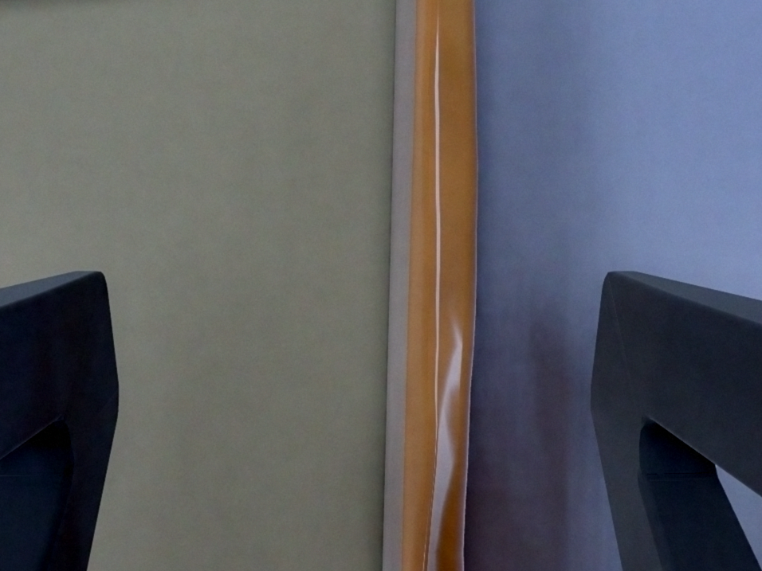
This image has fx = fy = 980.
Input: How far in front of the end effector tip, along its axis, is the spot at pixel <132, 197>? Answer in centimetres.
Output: 5.4 cm.
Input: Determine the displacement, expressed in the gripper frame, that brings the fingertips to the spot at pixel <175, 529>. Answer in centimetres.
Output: Left: 2.4 cm / down: 4.5 cm / forward: 2.5 cm.
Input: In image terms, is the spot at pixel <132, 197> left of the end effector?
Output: Yes.
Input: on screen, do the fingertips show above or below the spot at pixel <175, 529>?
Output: Above.
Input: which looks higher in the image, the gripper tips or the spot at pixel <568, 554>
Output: The gripper tips.
